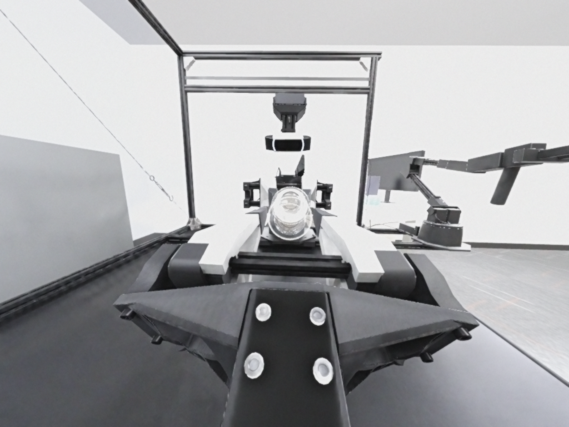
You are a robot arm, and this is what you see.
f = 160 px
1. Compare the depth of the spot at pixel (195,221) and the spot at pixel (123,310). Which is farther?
the spot at pixel (195,221)
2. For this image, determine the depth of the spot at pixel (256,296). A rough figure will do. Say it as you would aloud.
six centimetres
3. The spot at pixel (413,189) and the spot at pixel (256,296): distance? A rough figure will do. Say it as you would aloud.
one hundred eighty-four centimetres
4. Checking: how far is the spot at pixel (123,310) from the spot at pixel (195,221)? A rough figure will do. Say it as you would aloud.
seventy-two centimetres
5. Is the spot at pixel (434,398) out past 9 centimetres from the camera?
yes
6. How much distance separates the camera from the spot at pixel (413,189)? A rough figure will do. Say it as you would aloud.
one hundred forty-seven centimetres
